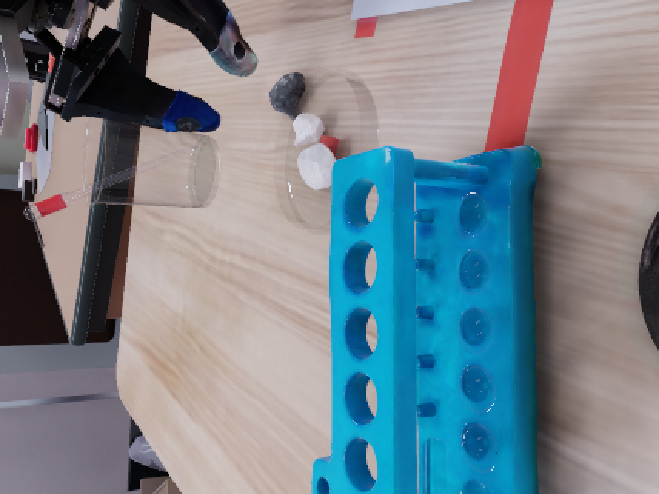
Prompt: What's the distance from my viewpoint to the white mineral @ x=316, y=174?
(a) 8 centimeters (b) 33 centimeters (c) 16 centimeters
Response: b

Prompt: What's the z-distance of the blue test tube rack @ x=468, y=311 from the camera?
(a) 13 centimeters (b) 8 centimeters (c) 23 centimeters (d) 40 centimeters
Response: c

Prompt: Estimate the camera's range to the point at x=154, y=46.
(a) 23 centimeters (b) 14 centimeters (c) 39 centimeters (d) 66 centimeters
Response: d

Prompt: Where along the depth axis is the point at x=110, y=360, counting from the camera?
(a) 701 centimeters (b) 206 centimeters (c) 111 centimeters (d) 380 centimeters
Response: b

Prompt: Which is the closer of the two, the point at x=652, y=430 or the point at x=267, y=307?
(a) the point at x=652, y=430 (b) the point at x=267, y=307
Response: a

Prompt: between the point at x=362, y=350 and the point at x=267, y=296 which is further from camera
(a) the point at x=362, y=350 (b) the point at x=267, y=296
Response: b

